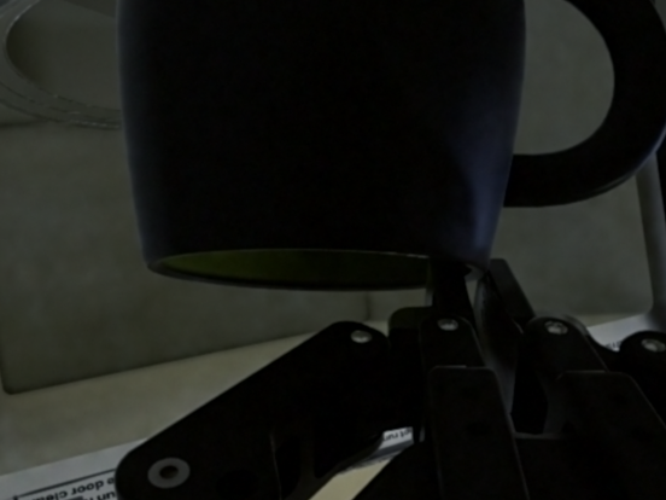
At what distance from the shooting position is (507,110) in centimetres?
14.2

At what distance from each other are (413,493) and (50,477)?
169 millimetres

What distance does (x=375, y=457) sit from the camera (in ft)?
0.848

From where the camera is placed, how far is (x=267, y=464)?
0.087 meters

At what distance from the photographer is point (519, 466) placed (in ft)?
0.264

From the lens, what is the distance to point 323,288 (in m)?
0.203

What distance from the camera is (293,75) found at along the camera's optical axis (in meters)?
0.120

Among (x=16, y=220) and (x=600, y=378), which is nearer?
(x=600, y=378)

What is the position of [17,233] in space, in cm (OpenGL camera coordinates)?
(-25.4, 0.9, -51.7)

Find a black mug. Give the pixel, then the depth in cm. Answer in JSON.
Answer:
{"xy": [307, 13], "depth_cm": 12.0}

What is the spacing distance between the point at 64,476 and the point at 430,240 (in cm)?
16.1

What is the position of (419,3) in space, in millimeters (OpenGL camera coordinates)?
(17, 47, -124)

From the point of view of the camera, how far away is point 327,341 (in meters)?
0.118

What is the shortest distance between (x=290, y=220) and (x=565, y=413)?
6.2 cm

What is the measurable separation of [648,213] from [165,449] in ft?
1.099

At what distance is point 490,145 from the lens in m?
0.137

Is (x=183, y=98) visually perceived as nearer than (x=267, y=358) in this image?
Yes

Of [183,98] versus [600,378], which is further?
[183,98]
